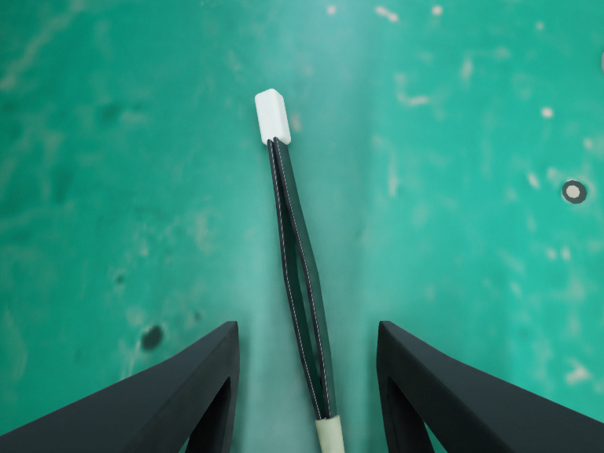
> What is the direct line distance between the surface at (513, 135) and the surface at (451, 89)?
Roughly 2.8 cm.
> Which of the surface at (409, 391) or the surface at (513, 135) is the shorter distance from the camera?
The surface at (409, 391).
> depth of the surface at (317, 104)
Roughly 16.5 cm.
